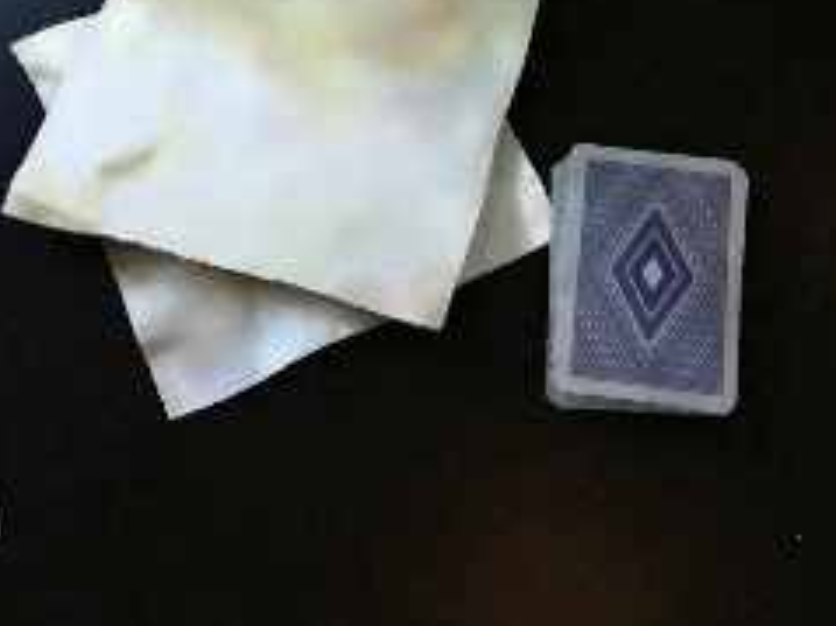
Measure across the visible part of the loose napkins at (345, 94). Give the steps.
Actual size ≈ 16.7 cm
Endpoints: (94, 24), (496, 137)
Apparent size = √((496 − 94)² + (137 − 24)²) = 418 px
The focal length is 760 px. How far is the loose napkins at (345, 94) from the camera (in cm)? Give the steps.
Distance = focal length × actual size / apparent size = 760 × 16.7 / 418 = 30.4 cm
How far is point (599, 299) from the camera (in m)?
0.269
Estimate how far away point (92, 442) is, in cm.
27.6
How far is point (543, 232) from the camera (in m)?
0.286
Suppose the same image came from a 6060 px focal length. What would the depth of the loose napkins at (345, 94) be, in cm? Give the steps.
Distance = focal length × actual size / apparent size = 6060 × 16.7 / 418 = 242.1 cm
